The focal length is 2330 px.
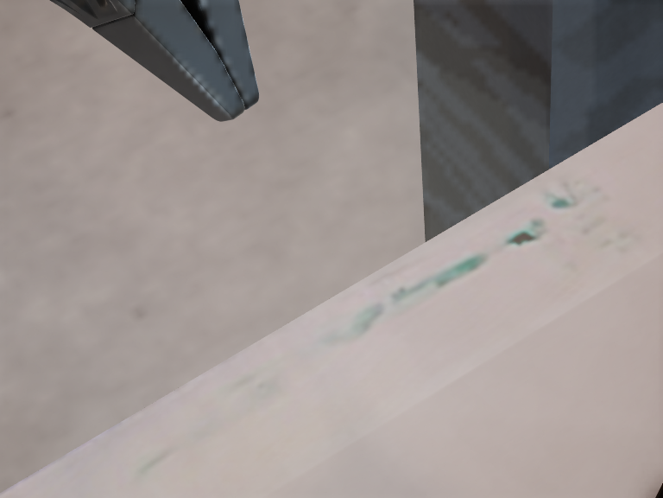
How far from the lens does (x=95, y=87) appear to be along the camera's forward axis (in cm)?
189.1

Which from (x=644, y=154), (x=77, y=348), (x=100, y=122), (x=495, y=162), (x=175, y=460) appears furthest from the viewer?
(x=100, y=122)

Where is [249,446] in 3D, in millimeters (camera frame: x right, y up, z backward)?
(-29, -70, -825)

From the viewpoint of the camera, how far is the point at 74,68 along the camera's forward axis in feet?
6.246

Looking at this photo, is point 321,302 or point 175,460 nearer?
point 175,460

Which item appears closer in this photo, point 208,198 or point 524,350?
point 524,350

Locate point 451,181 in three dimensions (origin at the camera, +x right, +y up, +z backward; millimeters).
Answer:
(76, 43, -1484)

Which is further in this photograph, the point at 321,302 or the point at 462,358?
the point at 321,302

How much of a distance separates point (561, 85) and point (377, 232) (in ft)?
1.734

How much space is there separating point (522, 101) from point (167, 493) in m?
0.552

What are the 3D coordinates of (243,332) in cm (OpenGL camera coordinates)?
(-6.6, -6.2, -174.2)

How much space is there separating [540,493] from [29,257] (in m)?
1.038

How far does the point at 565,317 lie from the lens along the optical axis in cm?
84.8

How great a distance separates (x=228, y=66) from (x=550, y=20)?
0.729 meters

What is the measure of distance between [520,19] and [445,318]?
0.441 m

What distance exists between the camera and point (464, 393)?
83.2 cm

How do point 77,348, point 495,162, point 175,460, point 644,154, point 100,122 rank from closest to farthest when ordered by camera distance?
point 175,460 < point 644,154 < point 495,162 < point 77,348 < point 100,122

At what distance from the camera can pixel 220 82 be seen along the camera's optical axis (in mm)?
515

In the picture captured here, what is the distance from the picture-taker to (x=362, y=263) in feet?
5.816

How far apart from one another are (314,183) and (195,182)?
0.094m

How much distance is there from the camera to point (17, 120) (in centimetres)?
187.5

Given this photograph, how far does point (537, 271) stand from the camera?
2.825 feet

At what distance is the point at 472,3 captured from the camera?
1.310 m
